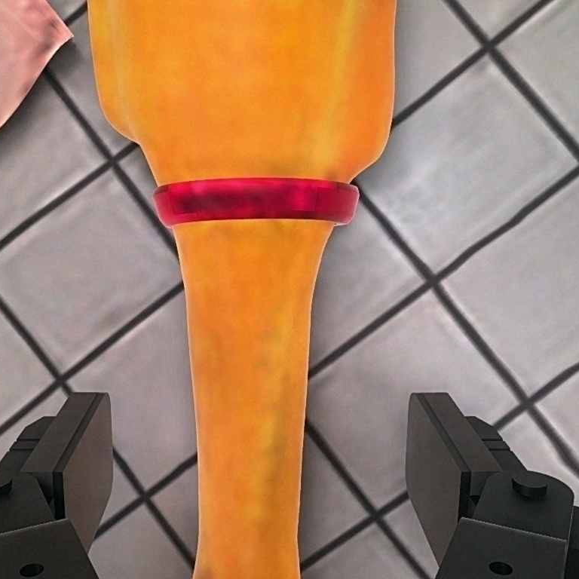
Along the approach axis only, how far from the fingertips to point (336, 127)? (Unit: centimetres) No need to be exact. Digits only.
2
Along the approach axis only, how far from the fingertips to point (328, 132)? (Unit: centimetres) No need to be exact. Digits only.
2
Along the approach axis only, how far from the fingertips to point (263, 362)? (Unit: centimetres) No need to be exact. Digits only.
1
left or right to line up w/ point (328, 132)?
right
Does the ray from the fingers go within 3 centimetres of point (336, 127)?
No
